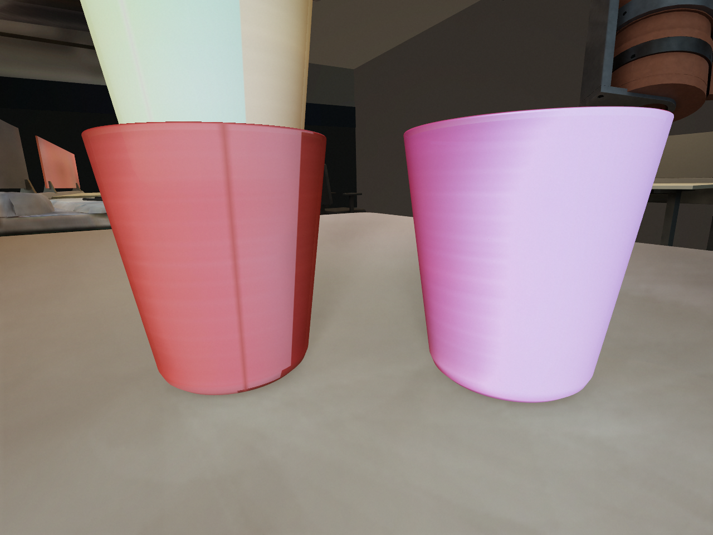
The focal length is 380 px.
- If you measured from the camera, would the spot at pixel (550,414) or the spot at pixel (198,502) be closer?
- the spot at pixel (198,502)
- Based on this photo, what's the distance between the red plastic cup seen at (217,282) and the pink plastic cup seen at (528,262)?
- 9 cm
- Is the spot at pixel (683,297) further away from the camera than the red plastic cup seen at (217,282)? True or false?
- true
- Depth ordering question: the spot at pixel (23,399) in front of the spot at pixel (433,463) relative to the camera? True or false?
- false
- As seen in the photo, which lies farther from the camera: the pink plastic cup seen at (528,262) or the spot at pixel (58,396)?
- the spot at pixel (58,396)
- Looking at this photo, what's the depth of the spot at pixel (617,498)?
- 8 cm
